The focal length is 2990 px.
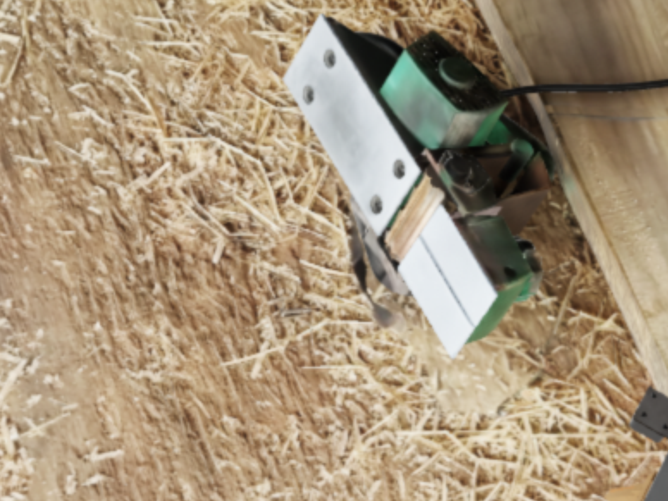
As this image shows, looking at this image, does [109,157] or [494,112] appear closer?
[494,112]

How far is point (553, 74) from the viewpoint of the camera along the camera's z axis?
2.455 m

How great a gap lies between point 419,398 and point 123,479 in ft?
0.797

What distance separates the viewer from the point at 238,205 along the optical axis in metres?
2.481

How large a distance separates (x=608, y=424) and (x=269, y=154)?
380mm

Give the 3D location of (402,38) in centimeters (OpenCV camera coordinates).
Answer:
(5.8, -18.1, 256.6)

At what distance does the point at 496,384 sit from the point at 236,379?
207mm

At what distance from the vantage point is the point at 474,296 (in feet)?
7.538

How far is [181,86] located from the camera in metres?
2.543

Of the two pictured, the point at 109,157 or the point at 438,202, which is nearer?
the point at 438,202

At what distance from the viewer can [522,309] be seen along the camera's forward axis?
94.95 inches

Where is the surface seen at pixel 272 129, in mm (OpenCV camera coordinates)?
(-51, -101, 2520)

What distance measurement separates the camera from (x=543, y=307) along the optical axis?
2.412 metres

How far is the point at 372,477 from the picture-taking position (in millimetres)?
2332

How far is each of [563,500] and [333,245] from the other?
30.0cm

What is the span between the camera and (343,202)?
2475 millimetres

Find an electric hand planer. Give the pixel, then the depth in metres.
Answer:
(448, 257), 2.318 metres
